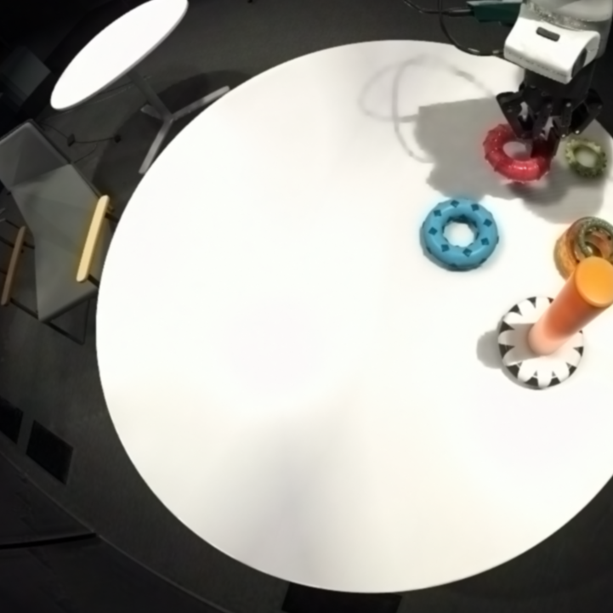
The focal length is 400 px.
nearer item, the point at x=207, y=246 vs the blue ring at pixel x=462, y=207 = blue ring at pixel x=462, y=207
greater camera distance (the red ring at pixel x=524, y=167, the point at x=304, y=199) = point at x=304, y=199
depth at the ring stacking stand at pixel x=539, y=345 (centimetres) = 36.2
